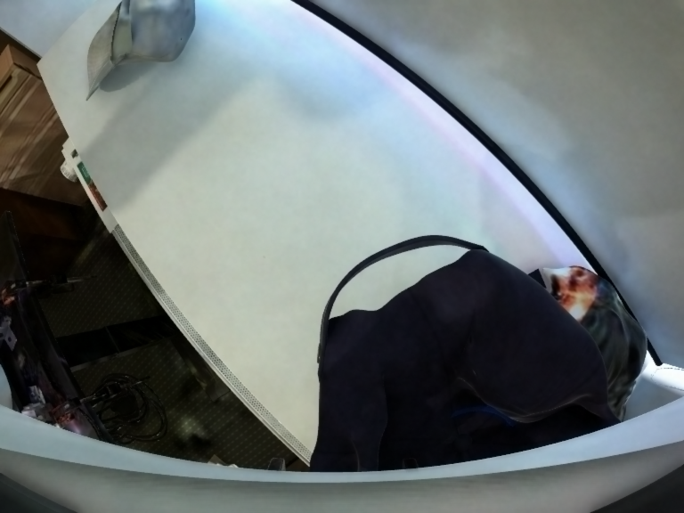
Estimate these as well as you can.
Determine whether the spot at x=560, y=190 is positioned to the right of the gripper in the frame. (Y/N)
Y.
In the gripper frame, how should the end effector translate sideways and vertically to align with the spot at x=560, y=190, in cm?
Shift 23.9 centimetres to the right and 20.4 centimetres up.
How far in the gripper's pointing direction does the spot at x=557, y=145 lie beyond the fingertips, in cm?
Approx. 8.5 centimetres.
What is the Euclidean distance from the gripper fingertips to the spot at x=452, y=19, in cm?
roughly 35.2 centimetres
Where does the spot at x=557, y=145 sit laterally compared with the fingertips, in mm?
Approximately 206 millimetres to the right.
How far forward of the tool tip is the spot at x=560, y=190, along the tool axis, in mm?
134 millimetres along the approach axis.
